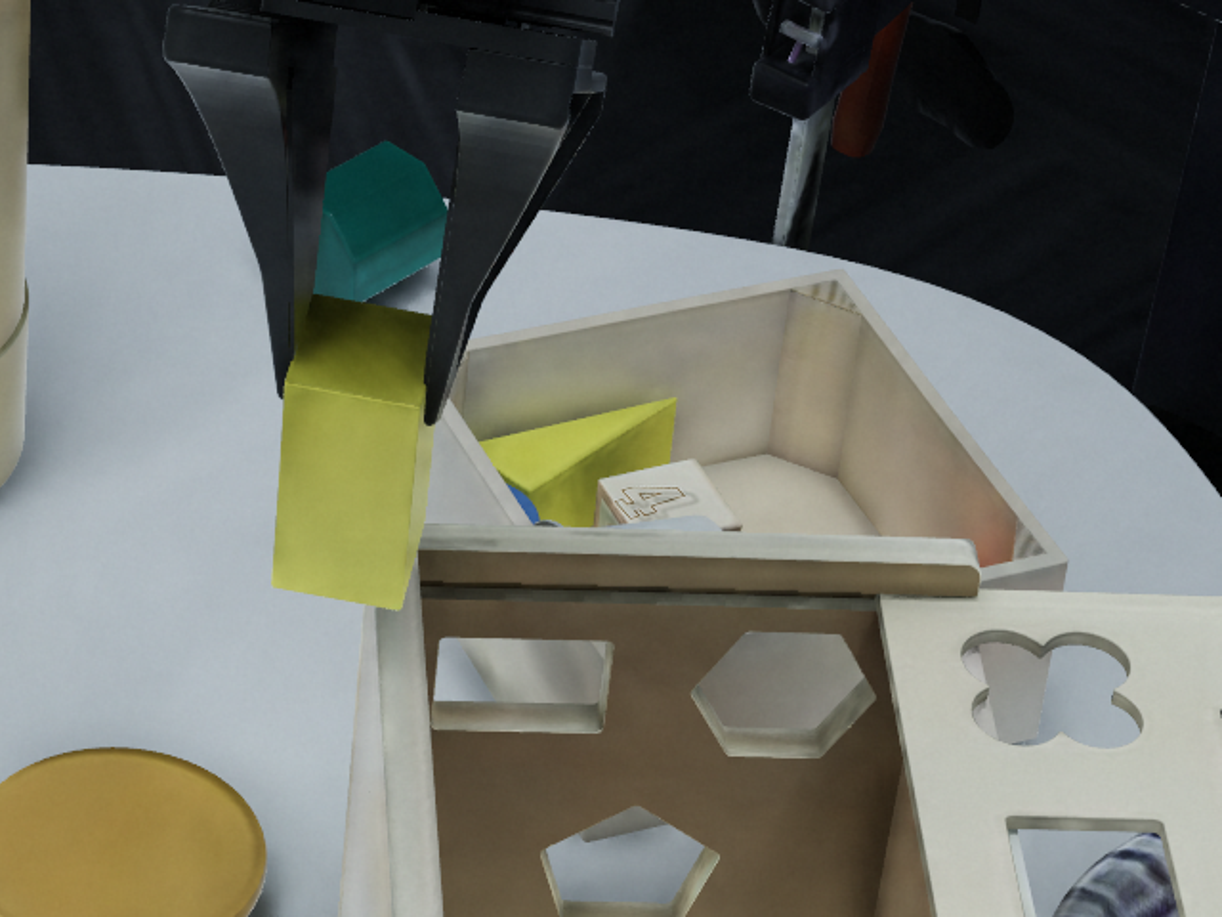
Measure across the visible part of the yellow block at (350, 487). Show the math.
True size ~ 6.6 cm
Edge pixels: (340, 599), (369, 303)
Size in pixels = sqrt((369 - 340)**2 + (599 - 303)**2) = 297 px
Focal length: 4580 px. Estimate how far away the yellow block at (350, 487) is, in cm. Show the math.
Distance = focal length * true size / size in pixels = 4580 * 6.6 / 297 = 101.8 cm
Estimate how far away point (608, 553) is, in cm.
103.7
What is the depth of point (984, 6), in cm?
278.2
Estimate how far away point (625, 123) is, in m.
2.653
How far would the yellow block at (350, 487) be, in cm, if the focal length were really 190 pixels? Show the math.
Distance = focal length * true size / size in pixels = 190 * 6.6 / 297 = 4.2 cm
